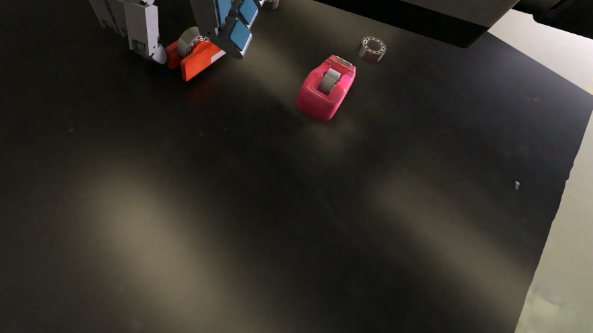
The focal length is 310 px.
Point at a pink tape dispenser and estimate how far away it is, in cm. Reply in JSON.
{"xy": [323, 106], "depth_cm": 38.9}
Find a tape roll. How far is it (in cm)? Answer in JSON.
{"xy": [368, 52], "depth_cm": 47.8}
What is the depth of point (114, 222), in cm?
31.3
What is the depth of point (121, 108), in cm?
38.3
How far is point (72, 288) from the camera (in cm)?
27.9
